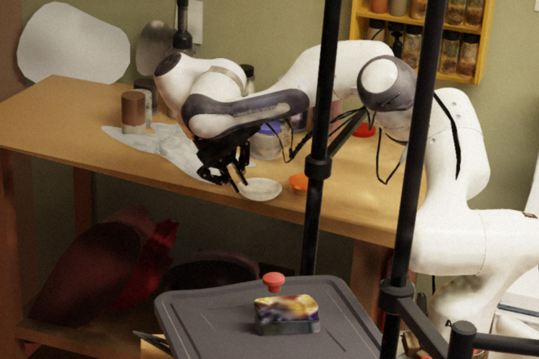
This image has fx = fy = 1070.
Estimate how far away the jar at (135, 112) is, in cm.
258.6
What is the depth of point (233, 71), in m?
2.122
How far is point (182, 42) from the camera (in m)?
2.685
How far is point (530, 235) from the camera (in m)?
1.780
